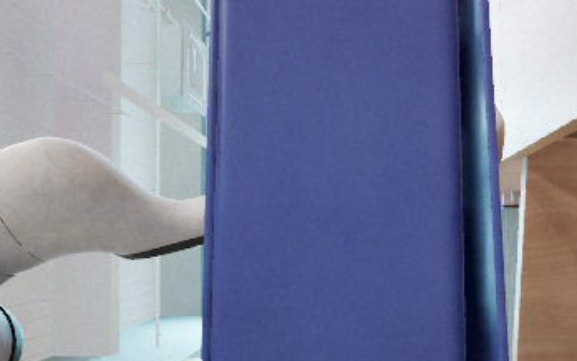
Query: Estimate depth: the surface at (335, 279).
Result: It's about 0.069 meters away.
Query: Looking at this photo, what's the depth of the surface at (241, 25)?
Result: Close to 0.074 meters.
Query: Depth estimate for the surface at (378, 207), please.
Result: 0.070 meters, roughly.
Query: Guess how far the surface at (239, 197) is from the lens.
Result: Around 0.072 meters.
